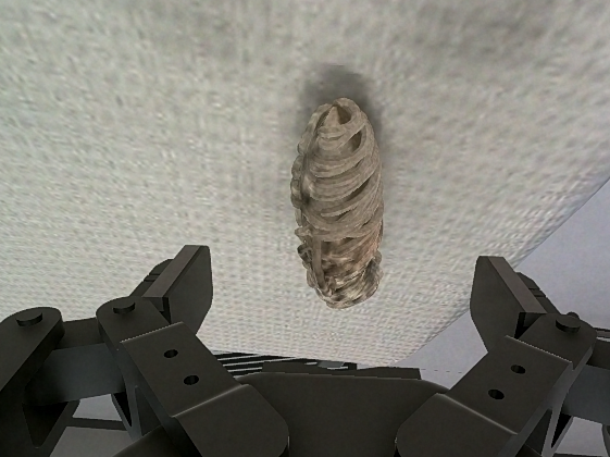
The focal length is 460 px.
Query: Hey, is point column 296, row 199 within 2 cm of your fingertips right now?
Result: no
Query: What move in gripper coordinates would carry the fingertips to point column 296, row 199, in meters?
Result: 0.019 m to the left, 0.012 m up and 0.042 m forward
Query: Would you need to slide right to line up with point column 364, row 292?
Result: yes
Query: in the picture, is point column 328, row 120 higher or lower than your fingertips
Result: higher
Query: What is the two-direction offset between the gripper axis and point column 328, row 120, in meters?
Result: 0.006 m to the left and 0.045 m up
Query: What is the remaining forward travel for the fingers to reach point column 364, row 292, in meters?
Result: 0.083 m
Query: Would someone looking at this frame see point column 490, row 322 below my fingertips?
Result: yes
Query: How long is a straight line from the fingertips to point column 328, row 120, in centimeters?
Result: 5.6 cm
